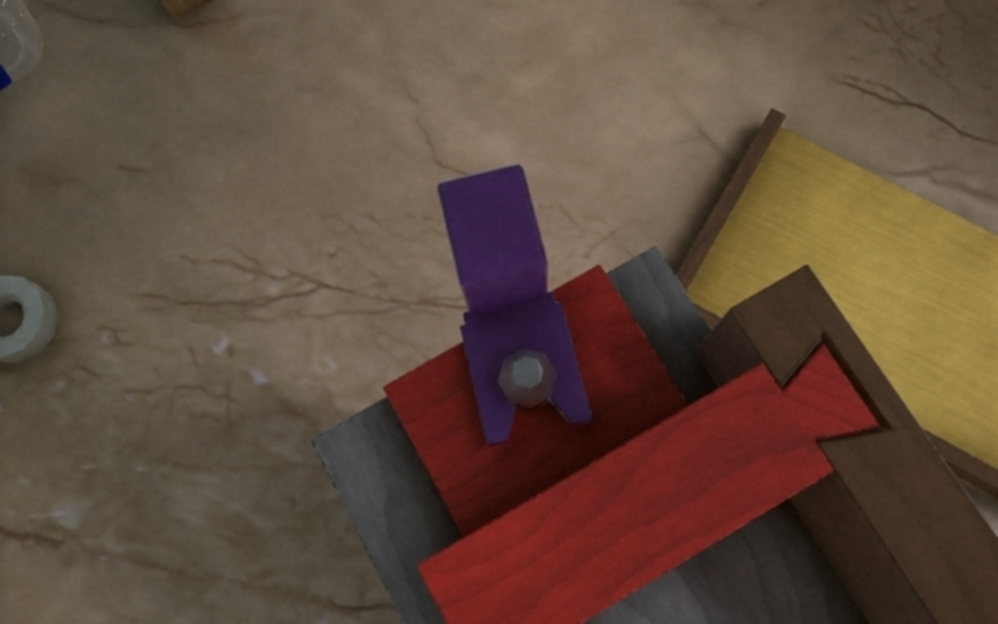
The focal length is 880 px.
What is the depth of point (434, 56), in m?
0.342
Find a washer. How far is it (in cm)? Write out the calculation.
Location: (39, 328)
Opposite edges: (29, 280), (29, 358)
Size in pixels = 358 - 280 = 78 px
True size: about 2.8 cm
Depth = focal length * true size / size in pixels = 880 * 2.8 / 78 = 31.6 cm
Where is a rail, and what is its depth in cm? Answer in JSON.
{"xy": [902, 573], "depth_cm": 12.1}
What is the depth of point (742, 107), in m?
0.331
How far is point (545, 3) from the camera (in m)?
0.346
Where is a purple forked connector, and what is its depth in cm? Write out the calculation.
Location: (519, 320)
Opposite edges: (462, 314), (553, 292)
Size in pixels = sqrt((553 - 462)^2 + (314 - 292)^2) = 94 px
True size: about 1.6 cm
Depth = focal length * true size / size in pixels = 880 * 1.6 / 94 = 15.0 cm
